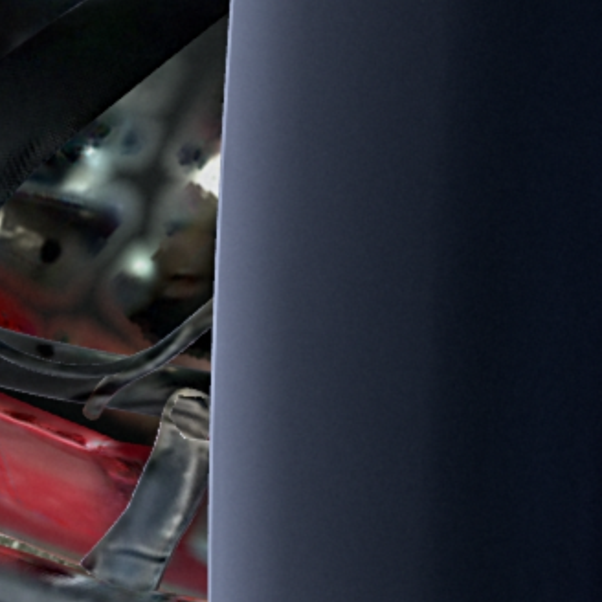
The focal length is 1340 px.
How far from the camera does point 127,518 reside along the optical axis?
310 millimetres

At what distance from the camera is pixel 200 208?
1.077 feet

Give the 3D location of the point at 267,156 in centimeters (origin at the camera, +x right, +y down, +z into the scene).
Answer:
(-0.3, -1.1, 10.8)

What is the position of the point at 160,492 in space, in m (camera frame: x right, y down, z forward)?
(-0.033, 0.045, 0.310)

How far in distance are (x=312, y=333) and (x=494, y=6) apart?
2.9 cm

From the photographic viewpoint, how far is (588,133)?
0.235 ft

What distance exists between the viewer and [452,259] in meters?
0.078

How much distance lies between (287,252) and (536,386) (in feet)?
0.109

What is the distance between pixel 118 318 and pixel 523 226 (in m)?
0.266

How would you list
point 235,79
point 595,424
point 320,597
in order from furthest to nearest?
1. point 235,79
2. point 320,597
3. point 595,424

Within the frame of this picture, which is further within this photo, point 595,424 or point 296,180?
point 296,180

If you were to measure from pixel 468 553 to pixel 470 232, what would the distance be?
1.8 centimetres

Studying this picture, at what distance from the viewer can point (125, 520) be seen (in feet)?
1.018

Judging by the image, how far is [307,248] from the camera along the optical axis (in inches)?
3.84

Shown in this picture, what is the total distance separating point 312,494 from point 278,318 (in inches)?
0.59

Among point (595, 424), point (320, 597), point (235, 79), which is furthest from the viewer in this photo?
point (235, 79)

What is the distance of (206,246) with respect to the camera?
0.328 metres

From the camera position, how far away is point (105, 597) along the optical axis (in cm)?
30.1

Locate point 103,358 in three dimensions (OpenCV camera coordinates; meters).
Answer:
(-0.045, 0.013, 0.307)

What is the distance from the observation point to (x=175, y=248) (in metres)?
0.330

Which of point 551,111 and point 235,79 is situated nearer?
point 551,111
